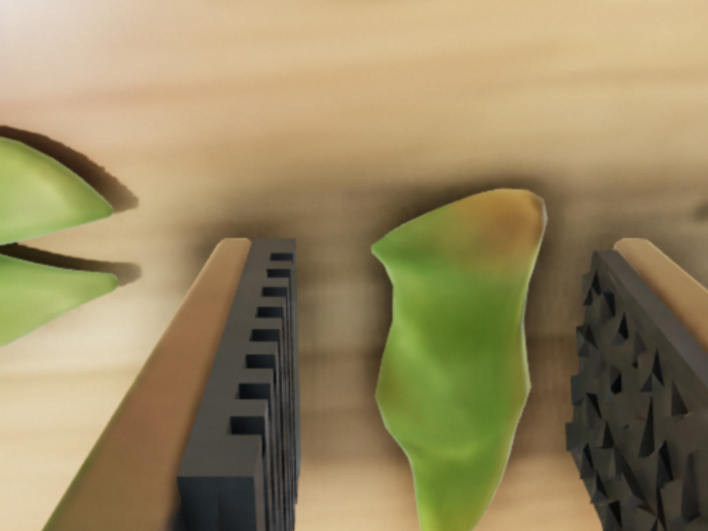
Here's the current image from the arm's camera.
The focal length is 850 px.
Tell me how far into the scene the pod shell seen at (447, 339) sits, measured from the camera. Measure in meters. Roughly 0.085 meters
Let me check the distance from pixel (14, 329) to the pod shell seen at (447, 339). Measure in meters. Roughly 0.044 meters
How far is pixel (419, 433) from where the picture was taken in meters? Roughly 0.091 meters
From pixel (23, 167), how far is pixel (383, 357) in meters? Roughly 0.041 meters
